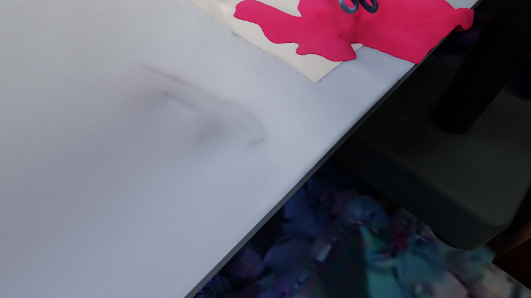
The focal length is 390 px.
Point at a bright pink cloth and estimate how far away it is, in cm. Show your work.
Location: (333, 32)
Endpoints: (235, 8), (473, 20)
Size in pixels = sqrt((473 - 235)^2 + (20 - 8)^2) = 238 px
Real size: about 55.6 cm
Depth = focal length * real size / size in pixels = 390 * 55.6 / 238 = 91.1 cm
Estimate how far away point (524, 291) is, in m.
1.22
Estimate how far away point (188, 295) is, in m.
0.52
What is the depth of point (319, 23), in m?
0.88
